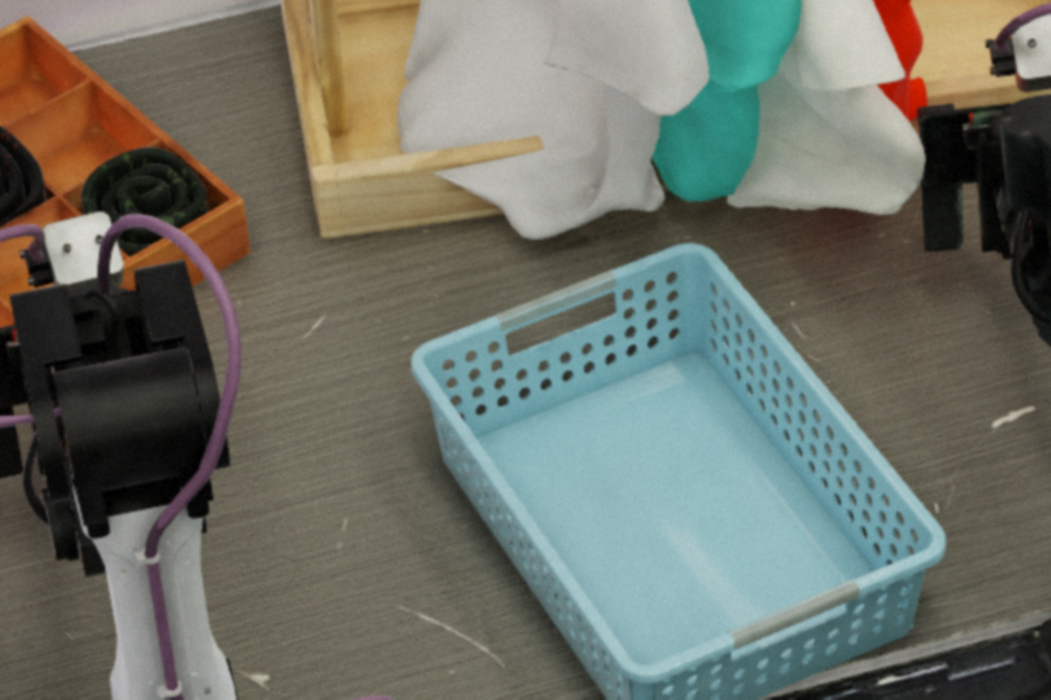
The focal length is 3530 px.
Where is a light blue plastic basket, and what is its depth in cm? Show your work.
Pixel: (782, 566)
Endpoints: (527, 583), (821, 381)
Apparent size = sqrt((821 - 527)^2 + (583 - 381)^2) = 357 px
Actual size: about 21.5 cm
Depth = focal length * actual size / apparent size = 3530 * 21.5 / 357 = 212.6 cm
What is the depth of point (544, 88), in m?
2.375
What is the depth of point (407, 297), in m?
2.335
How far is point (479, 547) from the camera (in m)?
2.164
